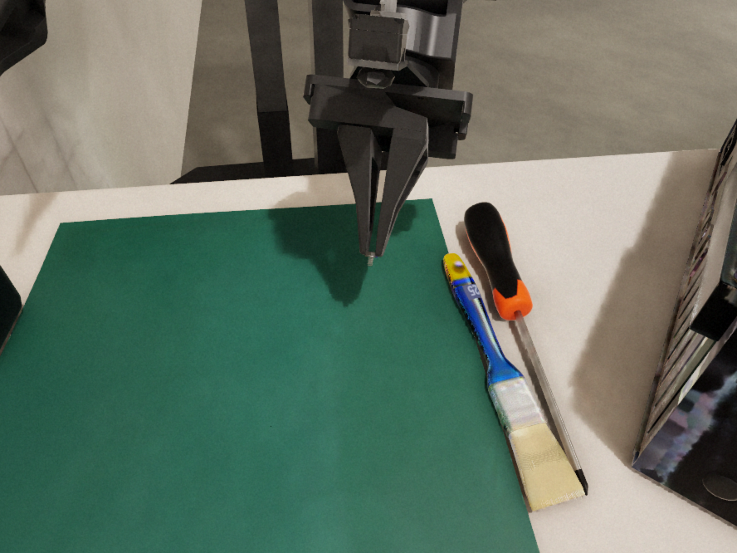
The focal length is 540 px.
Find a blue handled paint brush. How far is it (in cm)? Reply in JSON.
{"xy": [544, 467], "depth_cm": 30.5}
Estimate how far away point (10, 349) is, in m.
0.34
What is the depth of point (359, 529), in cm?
28.1
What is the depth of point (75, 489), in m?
0.28
